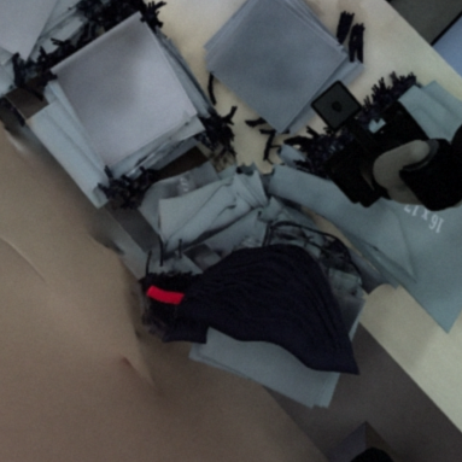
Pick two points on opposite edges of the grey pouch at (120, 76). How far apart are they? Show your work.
Actual size ≈ 16.9 cm
Edge pixels: (97, 38), (157, 137)
Apparent size = √((157 − 97)² + (137 − 38)²) = 116 px
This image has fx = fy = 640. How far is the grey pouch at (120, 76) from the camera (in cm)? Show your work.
Depth = focal length × actual size ÷ apparent size = 640 × 16.9 ÷ 116 = 93.2 cm
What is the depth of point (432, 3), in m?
1.56
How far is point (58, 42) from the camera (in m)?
1.01
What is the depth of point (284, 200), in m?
0.98
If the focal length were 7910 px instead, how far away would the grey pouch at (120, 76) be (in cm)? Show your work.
Depth = focal length × actual size ÷ apparent size = 7910 × 16.9 ÷ 116 = 1152.4 cm
